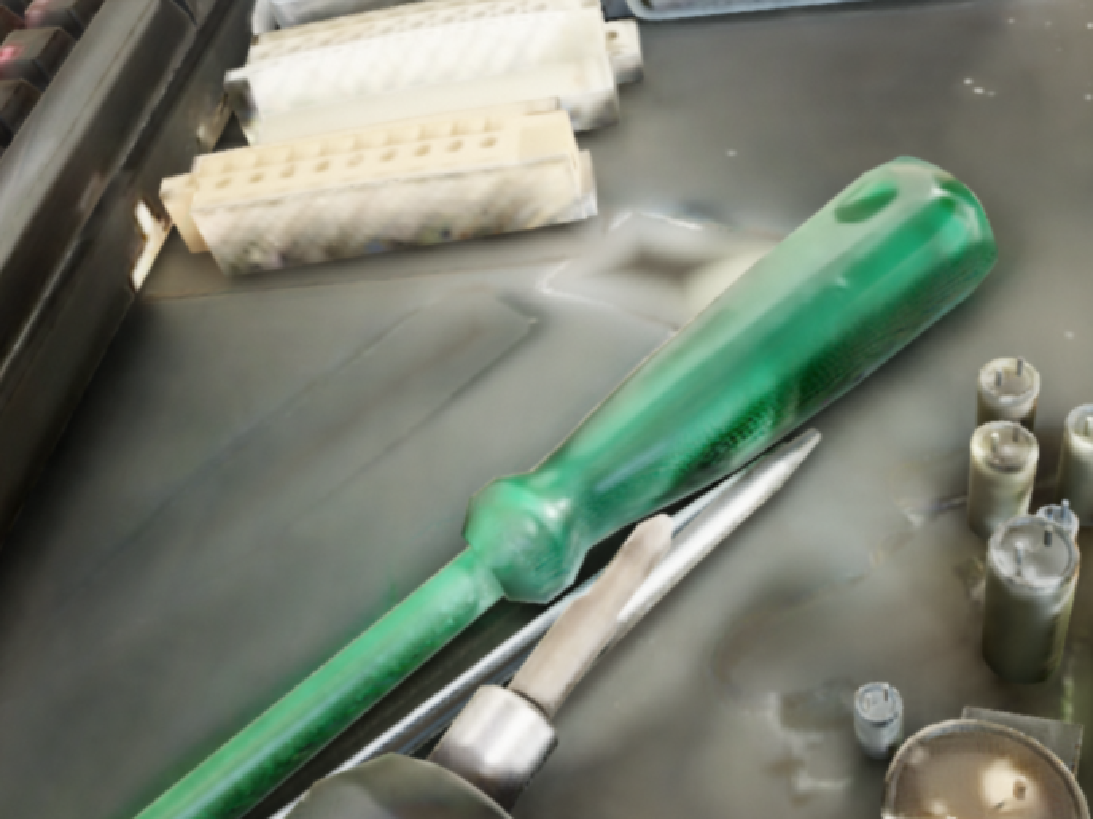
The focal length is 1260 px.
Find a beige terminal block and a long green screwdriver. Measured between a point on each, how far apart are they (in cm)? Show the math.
Beige terminal block: pixel (344, 167), depth ≈ 25.5 cm
Long green screwdriver: pixel (867, 271), depth ≈ 20.3 cm
Difference across the image ≈ 9.8 cm
Depth difference = 25.5 - 20.3 = 5.2 cm
Distance = sqrt(difference across the image^2 + depth difference^2) = sqrt(9.8^2 + 5.2^2) = 11.1 cm
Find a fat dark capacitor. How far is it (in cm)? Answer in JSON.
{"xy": [971, 816], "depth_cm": 14.0}
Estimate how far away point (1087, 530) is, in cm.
19.1
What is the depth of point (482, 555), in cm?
19.0
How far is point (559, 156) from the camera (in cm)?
24.6
